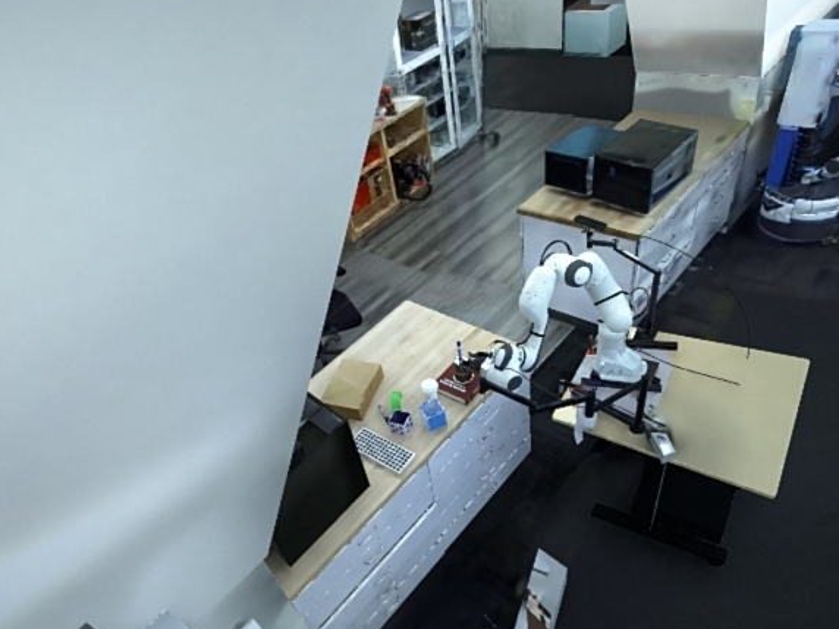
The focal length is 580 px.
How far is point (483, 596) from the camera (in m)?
2.902
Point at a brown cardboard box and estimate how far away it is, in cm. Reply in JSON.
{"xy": [361, 383], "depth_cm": 277.2}
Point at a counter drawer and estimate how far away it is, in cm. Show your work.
Position in the image: (348, 582)
Edge pixels: (307, 627), (431, 491)
Span in pixels = √((431 - 307)² + (627 - 491)²) = 184 px
True span ≈ 78.0 cm
Depth = focal length · true span / span in pixels = 580 · 78.0 / 184 = 245.9 cm
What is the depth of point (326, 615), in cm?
239.3
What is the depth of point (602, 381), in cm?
259.7
